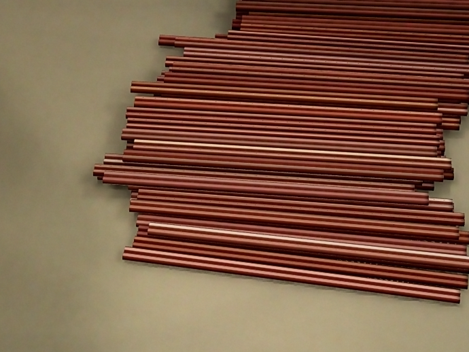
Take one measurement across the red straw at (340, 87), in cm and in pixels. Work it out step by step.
Actual span ≈ 13.0 cm
Opposite edges: (163, 77), (468, 95)
Span in pixels = √((468 − 163)² + (95 − 77)²) = 306 px
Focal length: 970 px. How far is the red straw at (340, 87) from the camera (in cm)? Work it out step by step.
Depth = focal length × actual span / span in pixels = 970 × 13.0 / 306 = 41.2 cm
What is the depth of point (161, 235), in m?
0.376
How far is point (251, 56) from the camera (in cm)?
42.5
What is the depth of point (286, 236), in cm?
37.6
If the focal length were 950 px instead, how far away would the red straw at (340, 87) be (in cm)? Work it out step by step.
Depth = focal length × actual span / span in pixels = 950 × 13.0 / 306 = 40.4 cm
